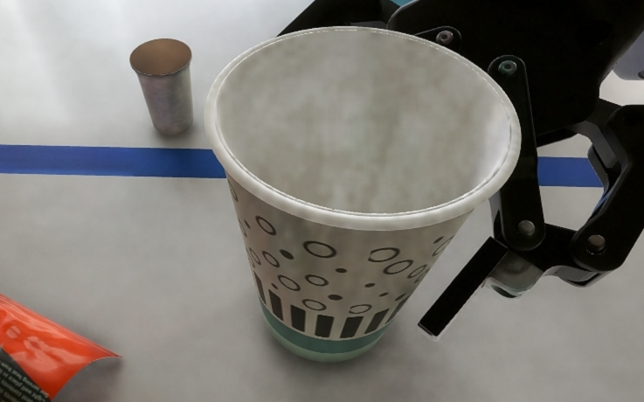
Question: whether the patterned paper cup at x=354, y=148 is farther from the viewer than the small tapered container at x=163, y=65
Answer: no

Question: Taking depth into account, what's the distance between the small tapered container at x=163, y=65 and pixel x=406, y=101?
Answer: 14.8cm

Question: Depth order question: does pixel x=314, y=168 come after pixel x=122, y=1 going away from the camera?
Answer: no

Question: What is the depth value of pixel x=277, y=18?
Answer: 38.2cm

Question: What's the range from the camera to pixel x=6, y=32?
Answer: 34.8cm

Question: Please give distance of the patterned paper cup at x=354, y=148 from pixel x=6, y=32.
Answer: 31.5cm

